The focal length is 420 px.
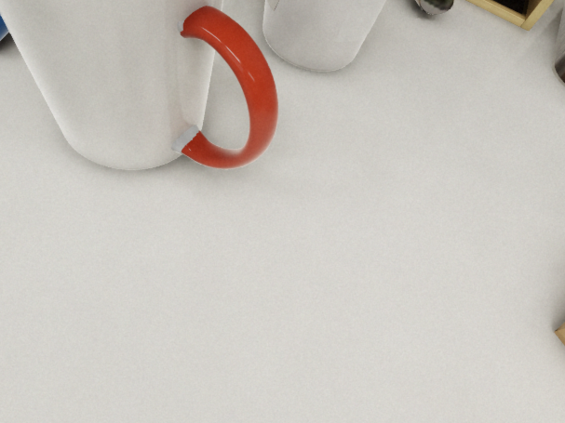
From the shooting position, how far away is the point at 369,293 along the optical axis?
0.713 ft

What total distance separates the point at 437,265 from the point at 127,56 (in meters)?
0.19

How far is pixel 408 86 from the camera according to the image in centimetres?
30.0

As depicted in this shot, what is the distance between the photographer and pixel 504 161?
0.28m

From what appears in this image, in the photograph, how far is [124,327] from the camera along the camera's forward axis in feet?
0.62

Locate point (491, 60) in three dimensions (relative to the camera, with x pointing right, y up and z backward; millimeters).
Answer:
(181, 131, -337)

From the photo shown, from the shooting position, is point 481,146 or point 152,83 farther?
point 481,146

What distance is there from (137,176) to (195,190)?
3.1 centimetres

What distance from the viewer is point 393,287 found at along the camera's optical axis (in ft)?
0.73

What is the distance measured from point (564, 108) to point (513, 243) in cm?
15.9

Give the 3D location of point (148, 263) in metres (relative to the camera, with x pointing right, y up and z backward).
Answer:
(-0.062, -0.023, -0.204)

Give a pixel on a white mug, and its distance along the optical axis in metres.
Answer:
(75, 44), 0.142 metres

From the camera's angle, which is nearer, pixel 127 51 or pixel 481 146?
pixel 127 51

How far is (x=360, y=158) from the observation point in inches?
10.18

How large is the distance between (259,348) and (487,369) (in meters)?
0.12

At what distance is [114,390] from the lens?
0.18m

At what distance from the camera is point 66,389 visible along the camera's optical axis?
17.5cm
